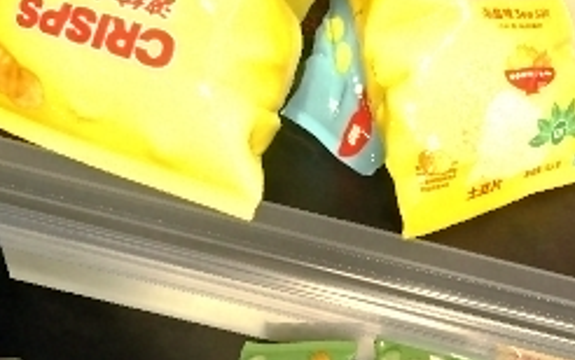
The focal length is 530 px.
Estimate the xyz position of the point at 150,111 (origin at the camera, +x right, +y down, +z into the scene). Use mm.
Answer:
(-68, -36, 302)

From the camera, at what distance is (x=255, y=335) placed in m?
0.782

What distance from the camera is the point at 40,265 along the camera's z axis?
834 millimetres

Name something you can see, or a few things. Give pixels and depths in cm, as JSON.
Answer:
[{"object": "large yellow chip bag", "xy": [482, 108], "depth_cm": 29.9}]

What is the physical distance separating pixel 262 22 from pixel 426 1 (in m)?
0.094

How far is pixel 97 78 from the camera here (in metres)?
0.303

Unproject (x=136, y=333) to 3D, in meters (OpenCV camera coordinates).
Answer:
(-0.196, 0.211, 0.785)

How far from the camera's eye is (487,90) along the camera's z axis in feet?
0.980

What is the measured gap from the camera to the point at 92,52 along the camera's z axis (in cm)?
29.8

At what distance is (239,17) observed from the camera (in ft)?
0.932

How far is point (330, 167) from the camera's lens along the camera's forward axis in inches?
14.06

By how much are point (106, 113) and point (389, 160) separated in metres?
0.156

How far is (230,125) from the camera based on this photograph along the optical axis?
0.968 feet
